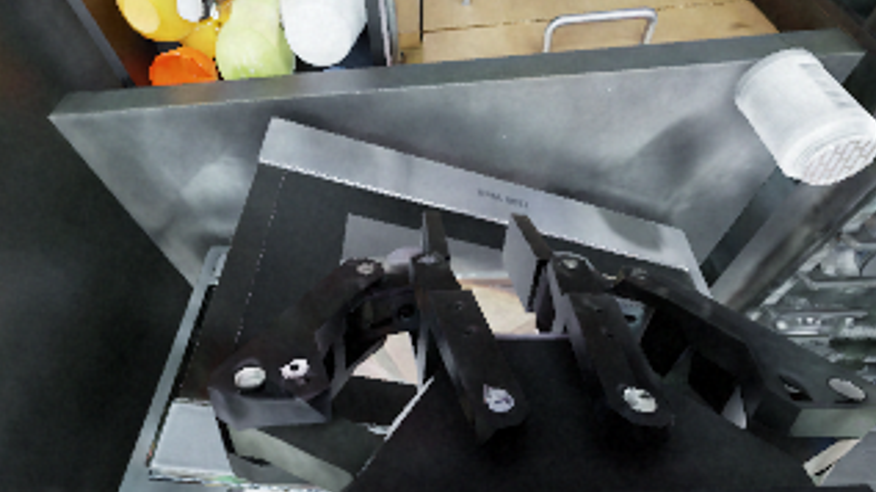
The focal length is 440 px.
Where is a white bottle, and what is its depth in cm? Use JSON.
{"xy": [813, 100], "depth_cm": 30.2}
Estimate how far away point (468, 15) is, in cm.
50.3
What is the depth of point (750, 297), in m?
0.487
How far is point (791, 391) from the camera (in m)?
0.087
